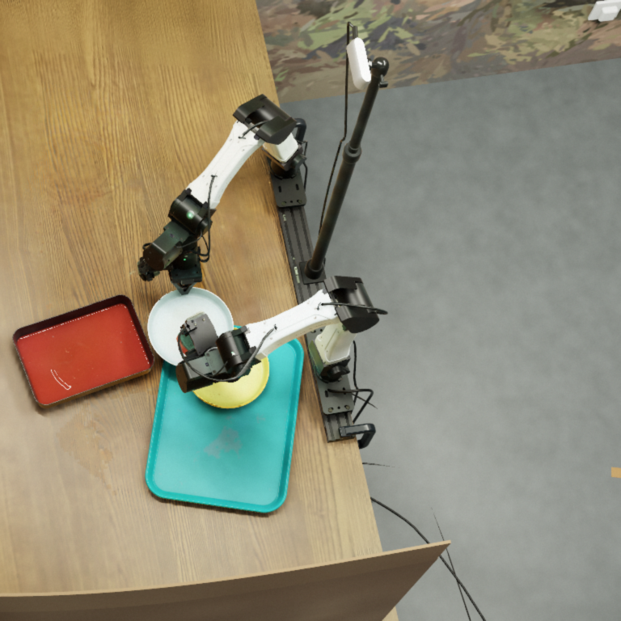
(1) Tell me the distance from the camera to the spot at column 177, row 264. Answer in m.
Solution: 3.18 meters
(2) Say how far the spot at column 238, row 382 is from the spot at column 187, row 445. Answer in m.
Solution: 0.18 meters
(3) what is distance of the spot at column 35, row 460 to the camera
Answer in m.
Solution: 3.18 meters
(4) distance from camera to the spot at column 352, row 490? Answer in m.
Solution: 3.24 meters
(5) quick q: the spot at column 187, row 445 under 2 meters from the cam?
Solution: no
(6) depth from camera for the spot at column 48, row 512
Answer in m.
Solution: 3.14 meters
(7) Is the spot at column 328, row 492 less than 2 meters from the camera?
Solution: no
(8) Find the distance between the spot at column 238, row 382 and the camera. Answer in m.
Solution: 3.29 meters
